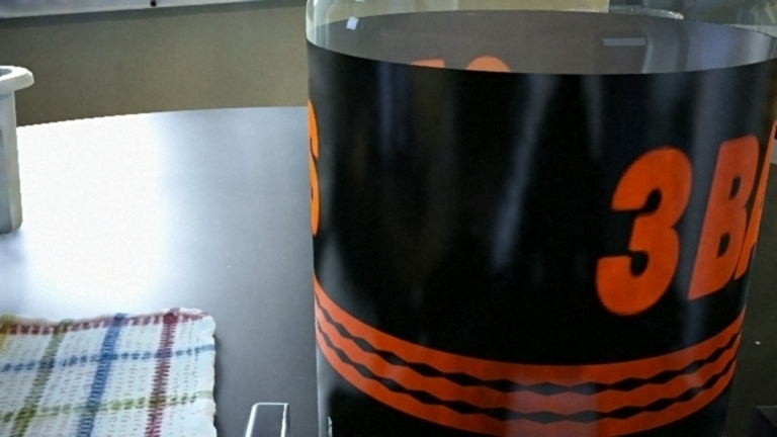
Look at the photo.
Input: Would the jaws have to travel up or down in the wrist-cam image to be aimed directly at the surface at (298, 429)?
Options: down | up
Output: down
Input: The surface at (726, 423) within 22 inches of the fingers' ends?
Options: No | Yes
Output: Yes
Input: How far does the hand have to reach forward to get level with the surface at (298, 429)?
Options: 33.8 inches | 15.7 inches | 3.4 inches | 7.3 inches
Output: 7.3 inches
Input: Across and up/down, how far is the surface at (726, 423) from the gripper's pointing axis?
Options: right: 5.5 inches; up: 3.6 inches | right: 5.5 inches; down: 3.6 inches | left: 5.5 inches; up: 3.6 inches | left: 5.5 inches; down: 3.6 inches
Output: right: 5.5 inches; down: 3.6 inches
